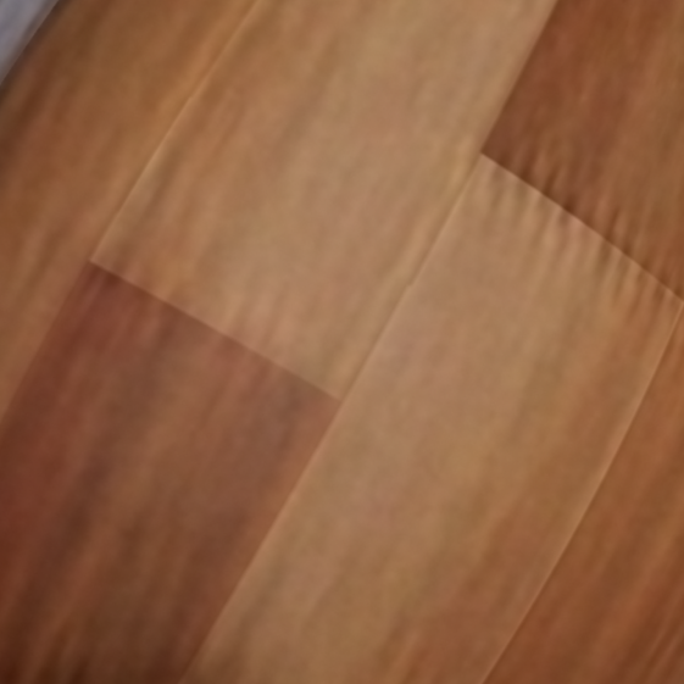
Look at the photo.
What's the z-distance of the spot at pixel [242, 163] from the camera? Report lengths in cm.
Roughly 7 centimetres.
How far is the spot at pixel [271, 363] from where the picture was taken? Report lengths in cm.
The camera is 7 centimetres from the spot at pixel [271, 363].
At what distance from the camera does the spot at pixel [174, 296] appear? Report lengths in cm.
7 centimetres or so.
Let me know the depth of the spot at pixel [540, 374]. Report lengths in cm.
It's about 8 centimetres away.
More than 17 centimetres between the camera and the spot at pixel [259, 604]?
No.
